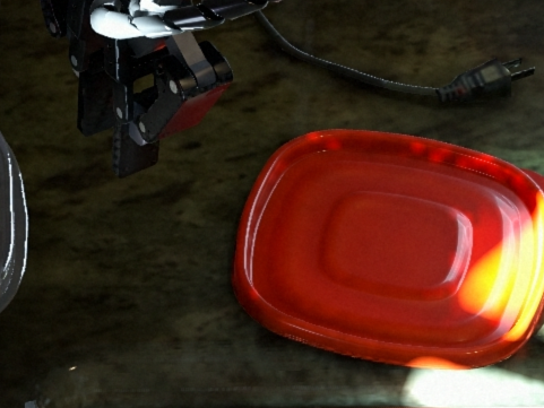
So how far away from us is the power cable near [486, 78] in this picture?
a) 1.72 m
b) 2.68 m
a

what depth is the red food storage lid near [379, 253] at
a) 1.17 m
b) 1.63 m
b

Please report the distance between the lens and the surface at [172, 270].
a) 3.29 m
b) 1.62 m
b

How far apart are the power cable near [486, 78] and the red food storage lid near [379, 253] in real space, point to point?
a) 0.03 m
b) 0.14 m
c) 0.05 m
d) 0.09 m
b

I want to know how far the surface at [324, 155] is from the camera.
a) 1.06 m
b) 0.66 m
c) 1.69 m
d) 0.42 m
c

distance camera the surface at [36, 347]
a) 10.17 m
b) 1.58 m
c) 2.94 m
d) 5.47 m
b

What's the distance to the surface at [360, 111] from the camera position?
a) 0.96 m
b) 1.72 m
b

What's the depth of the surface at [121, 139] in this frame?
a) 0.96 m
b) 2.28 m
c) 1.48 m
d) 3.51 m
c

